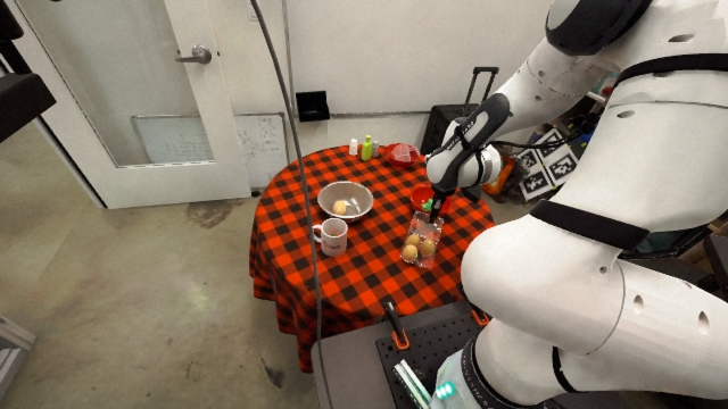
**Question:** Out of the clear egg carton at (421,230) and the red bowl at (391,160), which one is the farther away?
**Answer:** red bowl

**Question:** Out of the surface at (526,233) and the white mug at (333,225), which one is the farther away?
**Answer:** white mug at (333,225)

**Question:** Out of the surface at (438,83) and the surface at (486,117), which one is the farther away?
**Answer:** surface at (438,83)

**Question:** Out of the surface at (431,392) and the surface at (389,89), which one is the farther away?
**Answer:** surface at (389,89)

